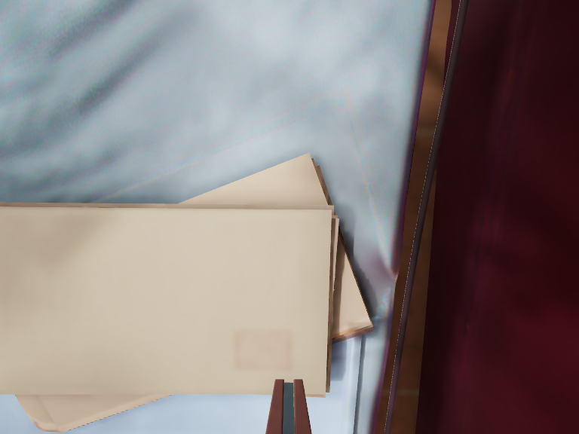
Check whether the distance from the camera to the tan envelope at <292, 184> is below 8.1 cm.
No.
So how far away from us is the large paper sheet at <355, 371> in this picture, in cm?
21.7 cm.
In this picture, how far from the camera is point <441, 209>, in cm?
60.4 cm.
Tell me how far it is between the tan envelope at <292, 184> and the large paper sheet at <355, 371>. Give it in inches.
5.6 in.
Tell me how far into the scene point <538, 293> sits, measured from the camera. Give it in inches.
14.6 in.
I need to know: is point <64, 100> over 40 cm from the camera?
No.
